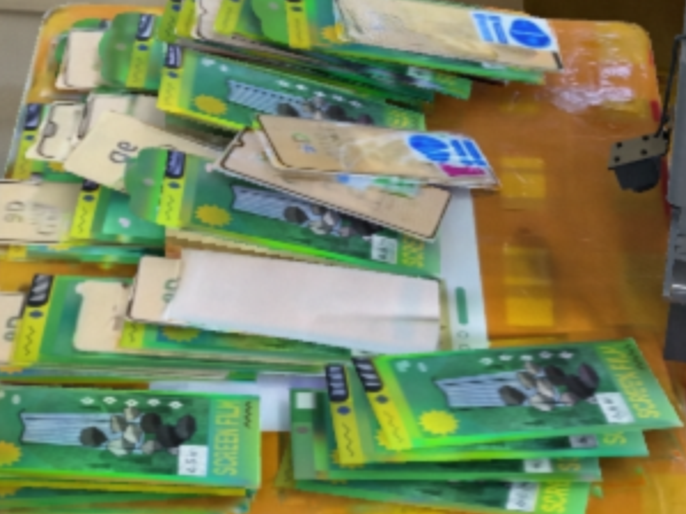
Input: If you measured from the camera, would the beige rectangular package located at 391,12 or the spot at 574,512 be closer? Use a full sentence.
Output: Between the beige rectangular package located at 391,12 and the spot at 574,512, the one closer to the camera is the spot at 574,512.
Input: how far is it the beige rectangular package located at 391,12 to the white sheet located at 251,292
Use a full sentence.
Output: distance from the beige rectangular package located at 391,12 to the white sheet located at 251,292 is roughly 0.3 metres
Input: Which one's nearer, the spot at 535,24 or the green package located at 524,384? Use a full sentence.
Output: Between the spot at 535,24 and the green package located at 524,384, the lens is nearest to the green package located at 524,384.
Input: Any idea how far the spot at 26,345 is from the spot at 535,24? Use a full sentence.
Output: The vector from the spot at 26,345 to the spot at 535,24 has a length of 0.5 metres.
Input: Tell me how far into the scene the white sheet located at 251,292 sits, measured from the camera. Use a full sentence.
Output: The camera sees the white sheet located at 251,292 at a depth of 1.9 metres.
Input: What's the depth to the spot at 28,161? Use a full sentence.
Output: Relative to the camera, the spot at 28,161 sits at a depth of 2.1 metres.
Input: Give the depth of the spot at 182,111 relative to the camera. Use a full sentence.
Output: The spot at 182,111 lies at roughly 2.1 metres from the camera.
Input: Quick one: depth of the spot at 26,345? Use a full sentence.
Output: As far as I can tell, the spot at 26,345 is 1.9 metres from the camera.
